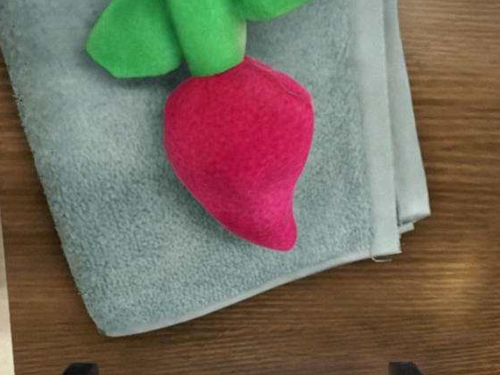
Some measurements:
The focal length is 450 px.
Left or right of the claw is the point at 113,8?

left

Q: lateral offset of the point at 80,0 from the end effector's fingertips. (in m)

0.061 meters left

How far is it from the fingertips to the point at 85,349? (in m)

0.127 meters

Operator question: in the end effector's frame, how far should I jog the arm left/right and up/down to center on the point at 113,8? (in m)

0.044 meters left, 0.111 meters up

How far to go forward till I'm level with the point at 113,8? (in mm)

40 millimeters

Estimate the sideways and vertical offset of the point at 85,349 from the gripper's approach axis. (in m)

0.079 meters left, 0.040 meters down

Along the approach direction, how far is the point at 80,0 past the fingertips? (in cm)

5.9 centimeters

